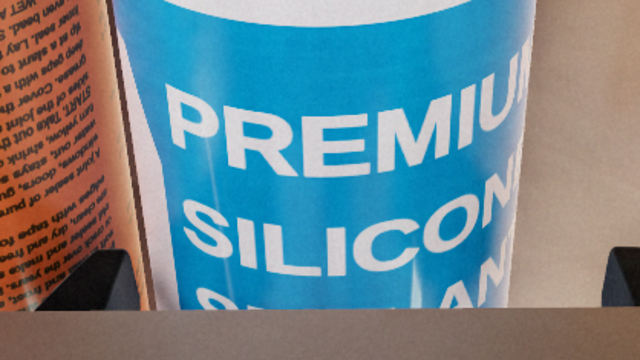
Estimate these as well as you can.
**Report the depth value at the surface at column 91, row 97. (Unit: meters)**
The camera is 0.141m from the surface at column 91, row 97.

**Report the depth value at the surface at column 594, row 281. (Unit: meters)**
The camera is 0.177m from the surface at column 594, row 281.

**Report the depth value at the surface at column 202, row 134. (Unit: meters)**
The camera is 0.116m from the surface at column 202, row 134.

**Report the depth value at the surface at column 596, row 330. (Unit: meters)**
The camera is 0.033m from the surface at column 596, row 330.

